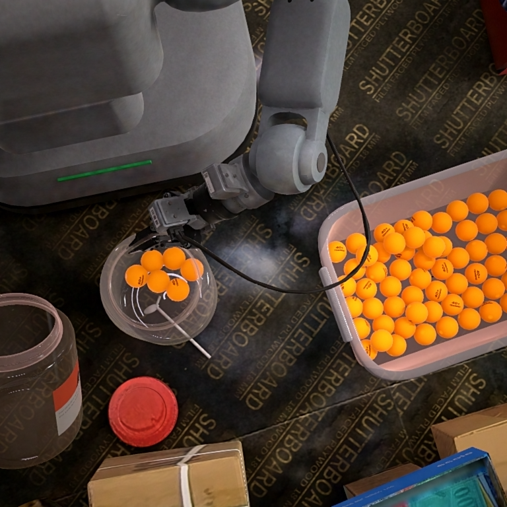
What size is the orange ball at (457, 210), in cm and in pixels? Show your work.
Physical span ≈ 4.2 cm
Edges: (451, 202), (464, 219)
Apparent span = √((464 − 451)² + (219 − 202)²) = 21 px
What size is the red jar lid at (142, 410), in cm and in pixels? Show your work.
Physical span ≈ 12.9 cm
Edges: (117, 436), (167, 386)
Apparent span = √((167 − 117)² + (436 − 386)²) = 71 px
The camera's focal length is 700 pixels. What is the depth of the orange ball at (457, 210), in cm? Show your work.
Depth = focal length × physical span ÷ apparent span = 700 × 4.2 ÷ 21 = 140.0 cm
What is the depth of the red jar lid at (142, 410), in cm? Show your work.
Depth = focal length × physical span ÷ apparent span = 700 × 12.9 ÷ 71 = 127.2 cm
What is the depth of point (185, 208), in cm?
97.4
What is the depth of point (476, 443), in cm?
103.8
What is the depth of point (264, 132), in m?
0.929
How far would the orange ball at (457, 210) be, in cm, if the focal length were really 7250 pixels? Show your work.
Depth = focal length × physical span ÷ apparent span = 7250 × 4.2 ÷ 21 = 1450.0 cm
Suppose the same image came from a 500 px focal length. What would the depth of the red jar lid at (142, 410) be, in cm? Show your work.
Depth = focal length × physical span ÷ apparent span = 500 × 12.9 ÷ 71 = 90.8 cm
